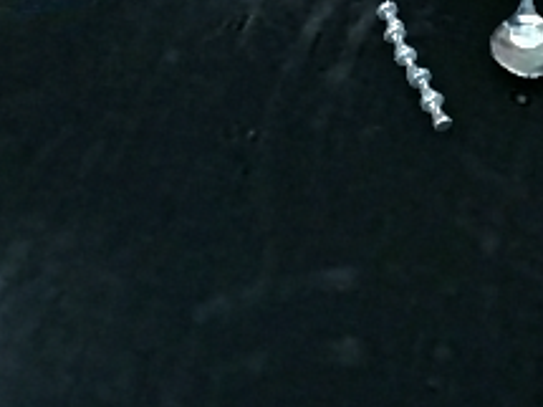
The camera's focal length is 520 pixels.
- Depth of the silver spoon at pixel (516, 39) from the viewer? No need to be exact. Reply in plain English.
- Seen from the camera, the silver spoon at pixel (516, 39) lies at a depth of 0.23 m.
- Report the depth value at the spot at pixel (397, 385). No need to be exact. Reply in plain English.
- The distance between the lens and the spot at pixel (397, 385) is 0.18 m.
- Estimate the extra distance from the camera to the spot at pixel (541, 8) compared with the spot at pixel (440, 388). No need to be exact. Reply in plain English.
- Seen from the camera, the spot at pixel (541, 8) lies further off than the spot at pixel (440, 388) by about 0.05 m.
- How far away does the spot at pixel (372, 170) sit from the point where this was shot? No need to be exact. Reply in plain English.
- Looking through the camera, the spot at pixel (372, 170) is about 0.22 m away.
